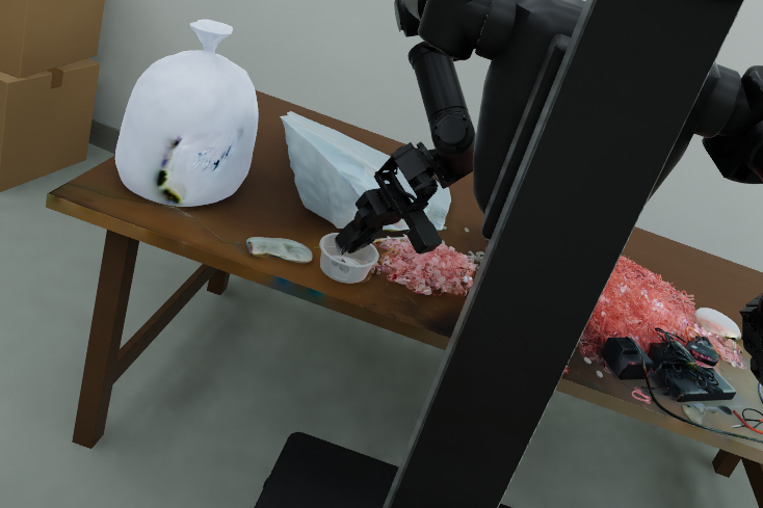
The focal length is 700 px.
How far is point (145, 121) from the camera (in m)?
1.34
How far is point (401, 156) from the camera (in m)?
1.22
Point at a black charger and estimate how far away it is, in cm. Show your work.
Location: (628, 367)
Edge pixels: (608, 338), (639, 379)
Apparent size = sqrt((639 - 608)**2 + (379 - 338)**2) = 51 px
Physical size ~ 9.8 cm
Distance from the camera = focal length * physical size / apparent size = 700 * 9.8 / 51 = 134.5 cm
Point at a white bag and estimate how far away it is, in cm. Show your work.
Location: (202, 100)
Edge pixels: (171, 205), (215, 21)
Apparent size = sqrt((215 - 171)**2 + (205 - 21)**2) = 189 px
Physical size ~ 38.4 cm
Distance from the camera = focal length * physical size / apparent size = 700 * 38.4 / 189 = 142.2 cm
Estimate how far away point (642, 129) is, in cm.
78.5
